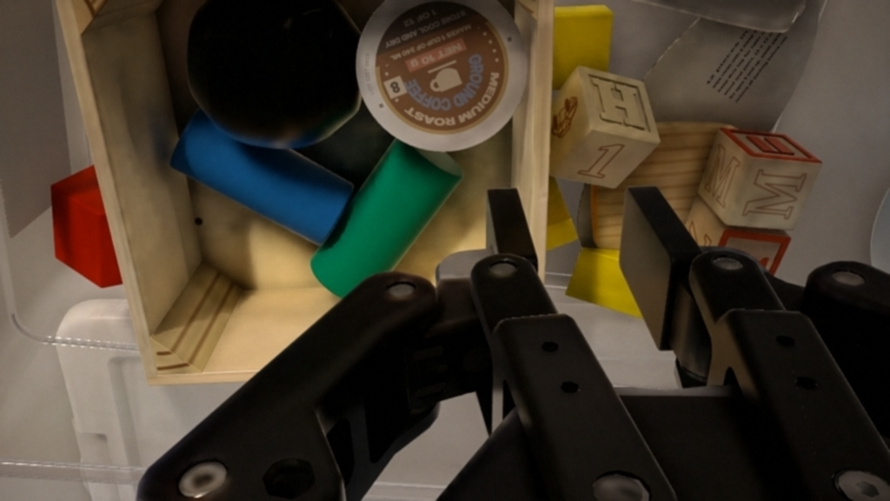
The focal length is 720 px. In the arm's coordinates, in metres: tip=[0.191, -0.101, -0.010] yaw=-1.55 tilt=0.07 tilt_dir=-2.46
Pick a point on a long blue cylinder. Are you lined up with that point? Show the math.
Long blue cylinder: at (278, 173)
Going straight down, the gripper lands at: (537, 157)
Offset right in the picture: about -0.081 m
Offset up in the picture: about -0.016 m
Picture right, in the arm's axes = (cos(yaw), sin(yaw)) = (cos(-1.55), sin(-1.55)) = (0.021, -1.000)
Picture up, in the arm's axes = (-sin(yaw), cos(yaw)) = (1.000, 0.021)
Move = offset right * picture right + offset up * picture up = -0.081 * (0.021, -1.000) + (-0.016) * (1.000, 0.021) = (-0.018, 0.081) m
Goal = tip + move = (0.191, -0.101) + (-0.018, 0.081) = (0.173, -0.020) m
Distance to move = sqrt((-0.018)^2 + 0.081^2) = 0.083 m
Lined up (within 0.02 m)? 0.083 >= 0.02, so no
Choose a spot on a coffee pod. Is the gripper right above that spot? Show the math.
Coffee pod: at (480, 65)
Going straight down, the gripper lands at: (537, 157)
Offset right in the picture: about -0.015 m
Offset up in the picture: about 0.023 m
Picture right, in the arm's axes = (cos(yaw), sin(yaw)) = (cos(-1.55), sin(-1.55)) = (0.021, -1.000)
Picture up, in the arm's axes = (-sin(yaw), cos(yaw)) = (1.000, 0.021)
Move = offset right * picture right + offset up * picture up = -0.015 * (0.021, -1.000) + 0.023 * (1.000, 0.021) = (0.023, 0.015) m
Goal = tip + move = (0.191, -0.101) + (0.023, 0.015) = (0.214, -0.086) m
Distance to move = sqrt(0.023^2 + 0.015^2) = 0.027 m
Lined up (within 0.02 m)? 0.027 >= 0.02, so no
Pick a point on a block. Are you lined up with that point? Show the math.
Block: at (762, 189)
Going straight down, the gripper lands at: (537, 157)
Offset right in the picture: about 0.097 m
Offset up in the picture: about -0.038 m
Picture right, in the arm's axes = (cos(yaw), sin(yaw)) = (cos(-1.55), sin(-1.55)) = (0.021, -1.000)
Picture up, in the arm's axes = (-sin(yaw), cos(yaw)) = (1.000, 0.021)
Move = offset right * picture right + offset up * picture up = 0.097 * (0.021, -1.000) + (-0.038) * (1.000, 0.021) = (-0.036, -0.098) m
Goal = tip + move = (0.191, -0.101) + (-0.036, -0.098) = (0.155, -0.199) m
Distance to move = sqrt((-0.036)^2 + (-0.098)^2) = 0.104 m
Lined up (within 0.02 m)? 0.104 >= 0.02, so no
